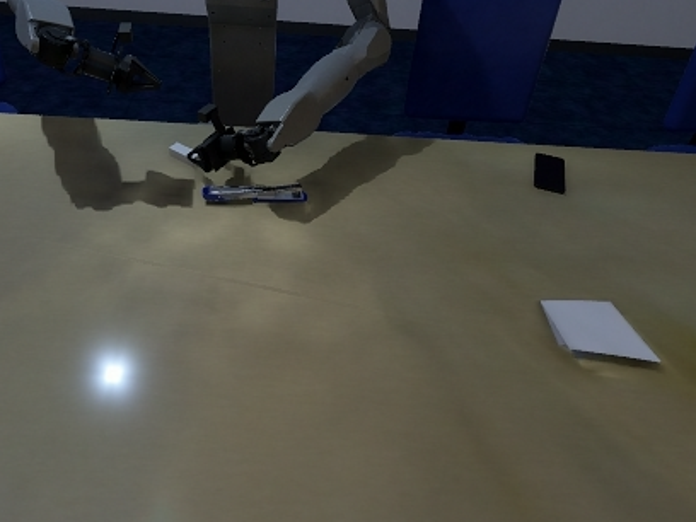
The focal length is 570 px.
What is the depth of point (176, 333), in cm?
101.6
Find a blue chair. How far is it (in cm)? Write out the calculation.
Pixel: (473, 50)
Opposite edges: (414, 47), (538, 73)
Size in pixels = sqrt((538 - 414)**2 + (73 - 47)**2) = 127 px
True size ~ 44.0 cm
Depth = focal length * true size / size in pixels = 570 * 44.0 / 127 = 197.5 cm
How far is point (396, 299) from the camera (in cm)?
111.3
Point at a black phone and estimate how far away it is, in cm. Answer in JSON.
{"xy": [548, 166], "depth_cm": 147.3}
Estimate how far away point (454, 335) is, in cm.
105.8
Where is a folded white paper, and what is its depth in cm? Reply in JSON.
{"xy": [621, 338], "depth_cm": 106.2}
